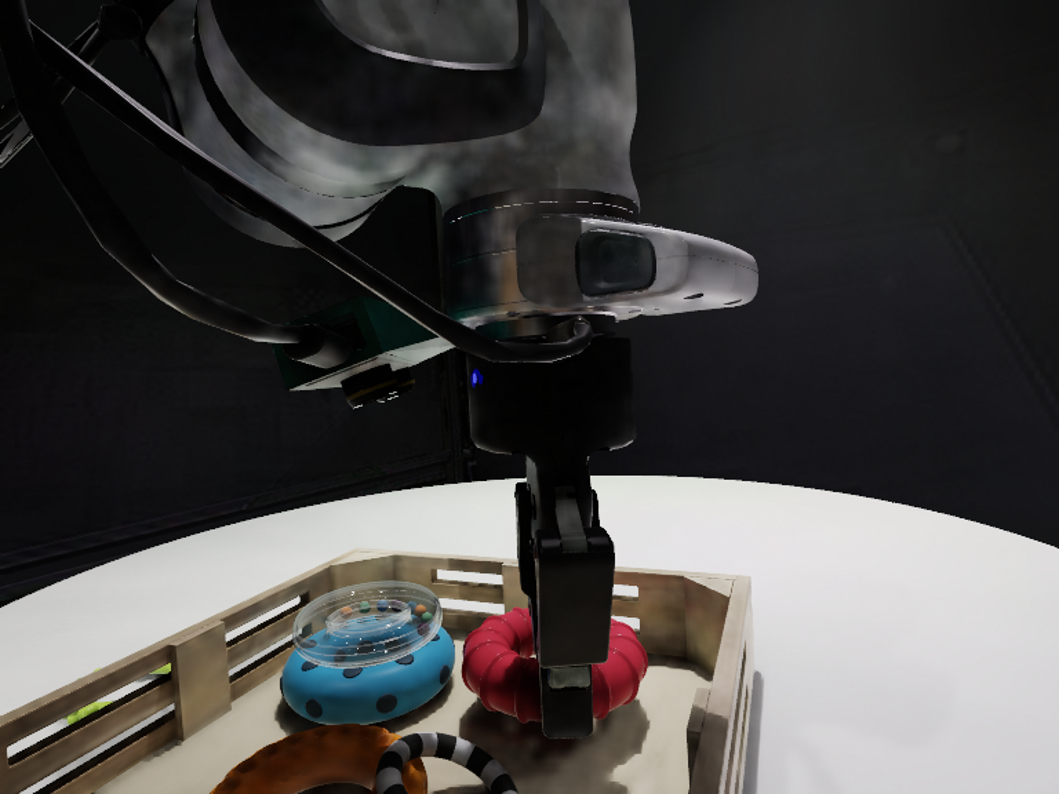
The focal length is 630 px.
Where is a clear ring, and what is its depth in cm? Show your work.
Pixel: (319, 629)
Opposite edges: (292, 636), (441, 612)
Size in the image = sqrt((441 - 292)^2 + (636 - 612)^2) = 151 px
Actual size ≈ 8.0 cm
Distance from the camera = focal length * actual size / size in the image = 630 * 8.0 / 151 = 33.4 cm
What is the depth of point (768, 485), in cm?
84.5
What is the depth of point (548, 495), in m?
0.251
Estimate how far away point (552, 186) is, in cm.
24.3
